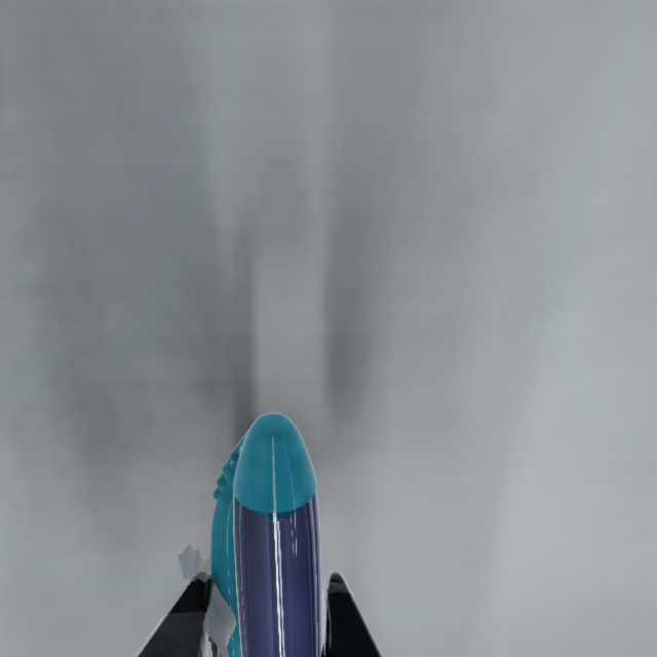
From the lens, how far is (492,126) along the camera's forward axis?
0.333ft

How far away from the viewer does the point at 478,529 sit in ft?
0.439

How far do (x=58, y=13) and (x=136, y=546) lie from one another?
3.63 inches

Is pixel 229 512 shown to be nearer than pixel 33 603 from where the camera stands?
Yes

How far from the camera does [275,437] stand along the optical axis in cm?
8.5

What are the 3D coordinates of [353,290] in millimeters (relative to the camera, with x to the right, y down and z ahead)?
(4, -6, 112)

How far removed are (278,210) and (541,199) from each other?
39 millimetres

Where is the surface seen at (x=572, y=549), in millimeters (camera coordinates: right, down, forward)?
(47, 42, 136)

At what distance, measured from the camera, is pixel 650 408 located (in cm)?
12.3

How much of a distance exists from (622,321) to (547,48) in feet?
0.148

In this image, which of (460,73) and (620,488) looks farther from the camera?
(620,488)

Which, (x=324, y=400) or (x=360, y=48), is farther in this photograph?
(x=324, y=400)

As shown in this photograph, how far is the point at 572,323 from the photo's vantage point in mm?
115

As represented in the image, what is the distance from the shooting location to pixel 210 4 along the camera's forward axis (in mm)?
94

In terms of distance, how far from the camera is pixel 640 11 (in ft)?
0.312

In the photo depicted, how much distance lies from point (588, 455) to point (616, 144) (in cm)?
5.5

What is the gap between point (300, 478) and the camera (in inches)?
3.40
